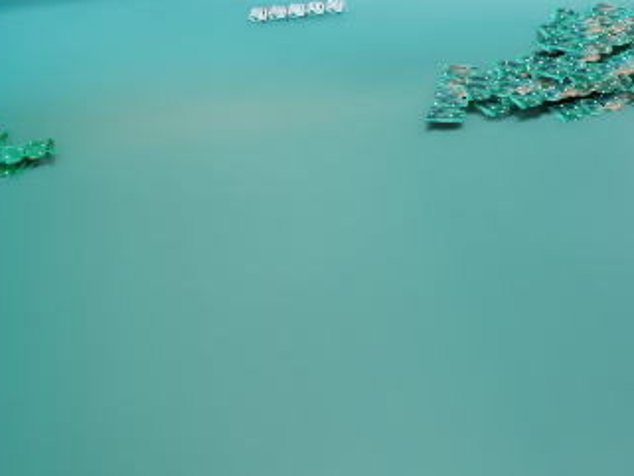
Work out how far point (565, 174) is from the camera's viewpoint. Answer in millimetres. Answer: 1258 mm
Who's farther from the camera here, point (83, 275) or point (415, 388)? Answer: Point (83, 275)
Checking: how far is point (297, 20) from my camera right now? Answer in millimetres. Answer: 1583 mm
